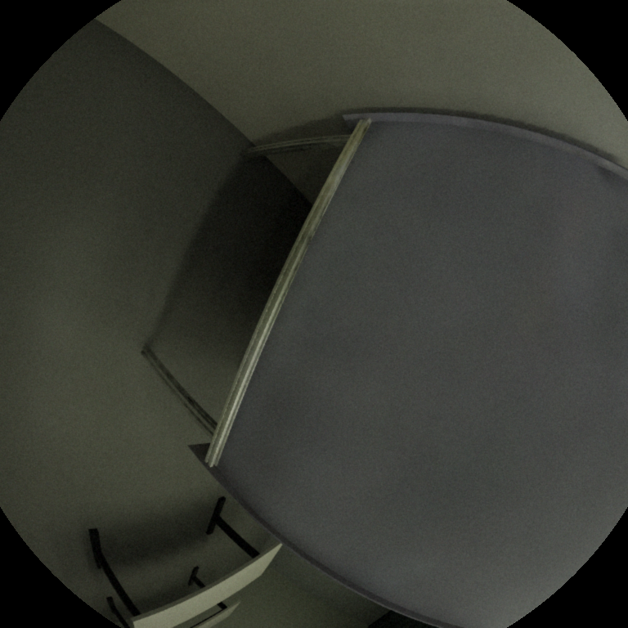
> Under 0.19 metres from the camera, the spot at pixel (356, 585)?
no
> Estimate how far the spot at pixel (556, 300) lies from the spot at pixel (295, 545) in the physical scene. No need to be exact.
about 0.78 metres
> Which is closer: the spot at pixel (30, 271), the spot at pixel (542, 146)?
the spot at pixel (542, 146)
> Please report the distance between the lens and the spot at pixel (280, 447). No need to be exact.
about 0.52 metres
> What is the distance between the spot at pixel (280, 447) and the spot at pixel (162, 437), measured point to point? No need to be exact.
about 1.20 metres
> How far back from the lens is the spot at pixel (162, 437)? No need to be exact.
about 1.23 metres
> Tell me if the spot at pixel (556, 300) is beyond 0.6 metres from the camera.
no
